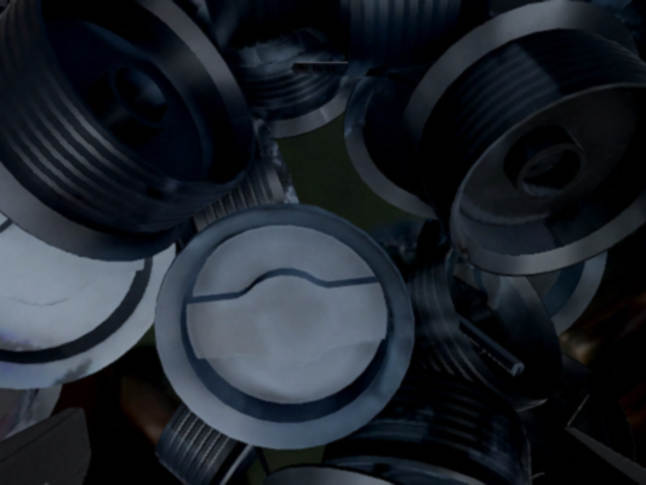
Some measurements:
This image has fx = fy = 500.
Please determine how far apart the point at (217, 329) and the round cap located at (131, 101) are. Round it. Roughly 0.07 m
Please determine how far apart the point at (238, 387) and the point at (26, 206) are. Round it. Roughly 0.09 m
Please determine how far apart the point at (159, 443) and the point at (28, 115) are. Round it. Roughly 0.16 m
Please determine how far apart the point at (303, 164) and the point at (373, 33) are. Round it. Roughly 0.13 m
